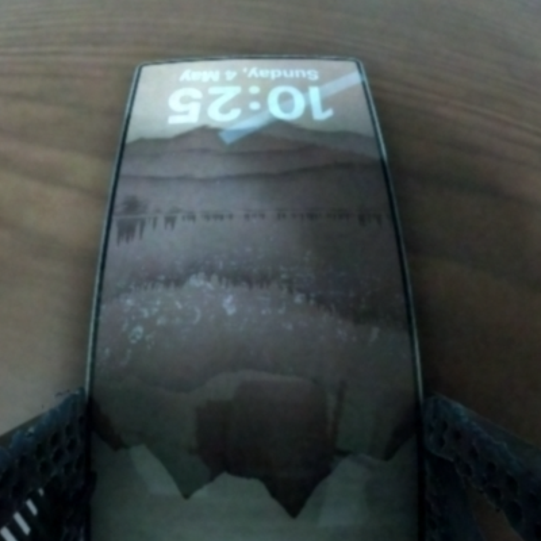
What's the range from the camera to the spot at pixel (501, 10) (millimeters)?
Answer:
161
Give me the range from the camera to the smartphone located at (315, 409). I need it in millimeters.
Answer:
86
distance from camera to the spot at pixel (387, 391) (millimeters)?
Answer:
88
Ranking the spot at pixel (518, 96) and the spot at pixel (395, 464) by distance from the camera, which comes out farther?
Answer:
spot at pixel (518, 96)
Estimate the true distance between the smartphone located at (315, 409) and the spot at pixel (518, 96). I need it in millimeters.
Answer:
148
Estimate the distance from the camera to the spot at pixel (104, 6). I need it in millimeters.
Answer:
154
